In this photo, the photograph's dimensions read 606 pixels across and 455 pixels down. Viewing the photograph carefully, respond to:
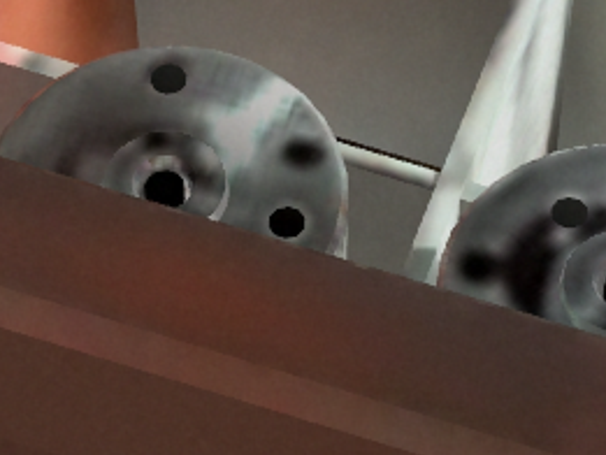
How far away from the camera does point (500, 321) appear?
0.387 m

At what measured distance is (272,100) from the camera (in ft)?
1.454

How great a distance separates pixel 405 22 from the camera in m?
0.514

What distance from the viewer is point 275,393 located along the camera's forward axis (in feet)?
1.261

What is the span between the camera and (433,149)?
1.744ft

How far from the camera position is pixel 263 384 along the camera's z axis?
384mm

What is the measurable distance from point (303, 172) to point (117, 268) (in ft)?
0.171

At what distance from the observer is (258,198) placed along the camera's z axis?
437mm

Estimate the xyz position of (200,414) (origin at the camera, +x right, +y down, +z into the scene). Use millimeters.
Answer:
(-9, 16, 390)

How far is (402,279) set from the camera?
38.9 cm

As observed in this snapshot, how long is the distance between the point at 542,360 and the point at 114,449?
0.041 metres

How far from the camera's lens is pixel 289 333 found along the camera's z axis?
0.386 m

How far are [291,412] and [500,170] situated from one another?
0.104m

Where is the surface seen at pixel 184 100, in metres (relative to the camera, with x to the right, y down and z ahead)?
(-0.012, -0.013, 0.443)

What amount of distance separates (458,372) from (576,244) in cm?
4.9

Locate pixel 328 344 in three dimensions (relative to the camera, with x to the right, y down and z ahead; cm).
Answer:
(0.2, 1.0, 38.5)
